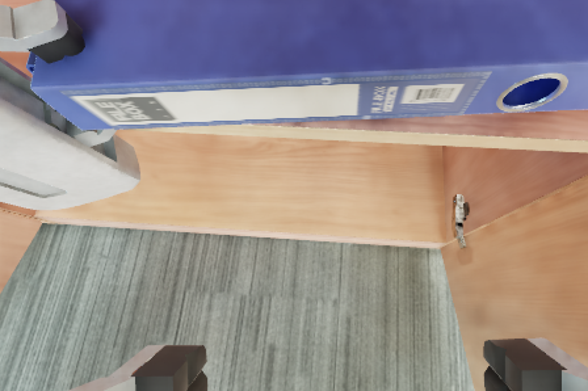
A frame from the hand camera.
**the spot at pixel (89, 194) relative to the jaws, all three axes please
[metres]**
0.186 m to the left / 0.046 m up / 0.141 m forward

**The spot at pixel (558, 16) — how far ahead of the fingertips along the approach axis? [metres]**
0.054 m

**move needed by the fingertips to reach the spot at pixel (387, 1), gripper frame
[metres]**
0.021 m to the right / 0.135 m up / 0.059 m forward

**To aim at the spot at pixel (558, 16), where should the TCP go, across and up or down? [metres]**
0.095 m to the right / 0.125 m up

